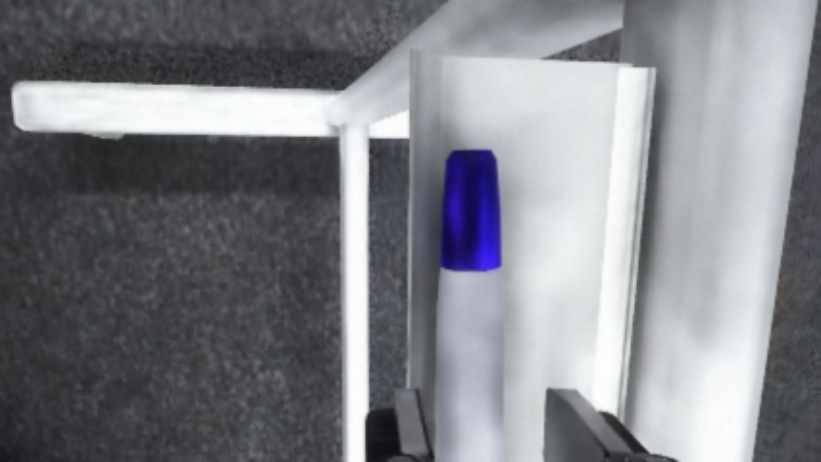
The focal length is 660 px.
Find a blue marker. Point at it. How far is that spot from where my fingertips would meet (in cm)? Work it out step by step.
Where the fingertips would meet: pixel (484, 418), depth ≈ 17.0 cm
Blue marker: pixel (472, 407), depth ≈ 16.6 cm
Ahead = object depth − fingertip depth = 16.6 − 17.0 = -0.4 cm
Right of the fingertips ≈ -0.4 cm
Down from the fingertips ≈ -0.3 cm
Total distance = √(ahead² + right² + down²) = √((-0.4)² + (-0.4)² + (-0.3)²) = 0.6 cm
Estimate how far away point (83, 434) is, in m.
0.932
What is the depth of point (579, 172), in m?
0.176
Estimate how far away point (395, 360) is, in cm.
100.1
